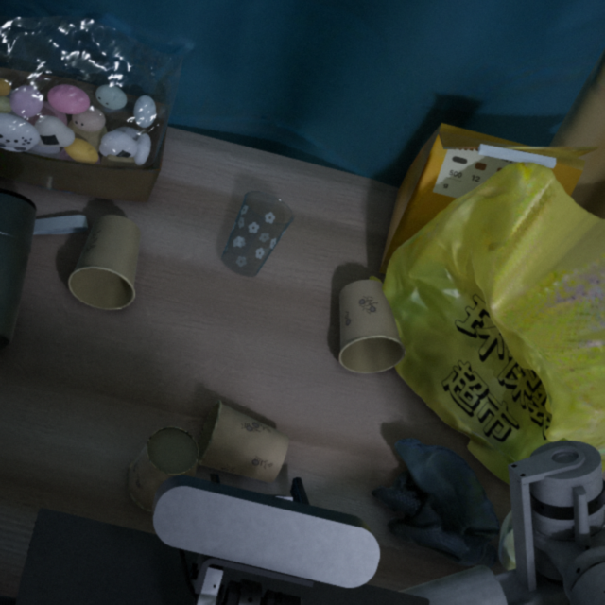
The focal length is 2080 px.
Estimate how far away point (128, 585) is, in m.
1.528
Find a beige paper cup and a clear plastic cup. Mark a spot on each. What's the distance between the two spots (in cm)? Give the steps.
Beige paper cup: pixel (225, 440), depth ~ 214.1 cm
Clear plastic cup: pixel (252, 217), depth ~ 228.6 cm
Offset across the image ~ 23.6 cm
Depth offset = 228.6 - 214.1 = 14.5 cm
Distance = sqrt(offset across the image**2 + depth offset**2) = sqrt(23.6**2 + 14.5**2) = 27.7 cm
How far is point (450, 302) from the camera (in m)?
2.213
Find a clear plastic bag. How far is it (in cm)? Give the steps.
Location: (58, 112)
Edges: (74, 160), (94, 19)
Apparent size = sqrt((94 - 74)**2 + (160 - 19)**2) = 142 px
True size ~ 15.5 cm
Distance = focal length * true size / apparent size = 2080 * 15.5 / 142 = 227.0 cm
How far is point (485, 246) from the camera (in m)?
2.128
